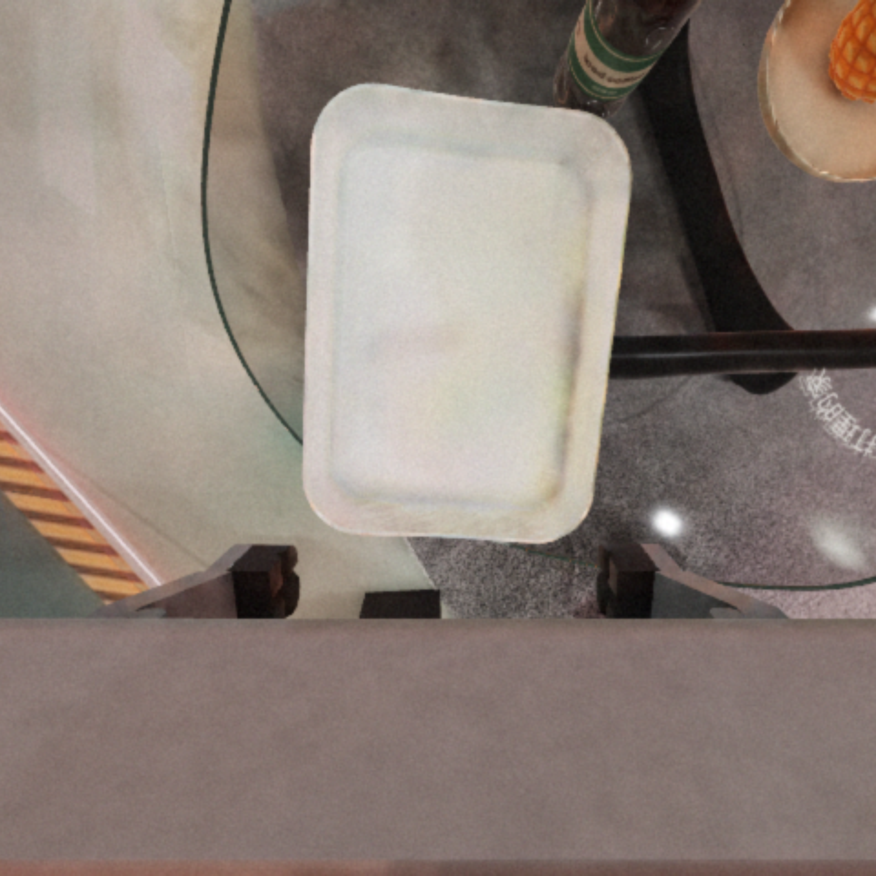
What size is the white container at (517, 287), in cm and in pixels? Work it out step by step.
True span ~ 36.5 cm
Edge pixels: (453, 538), (474, 98)
Apparent span = sqrt((474 - 453)**2 + (538 - 98)**2) = 441 px
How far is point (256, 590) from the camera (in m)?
0.11
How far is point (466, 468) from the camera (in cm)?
50.5
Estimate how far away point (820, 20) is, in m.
0.46
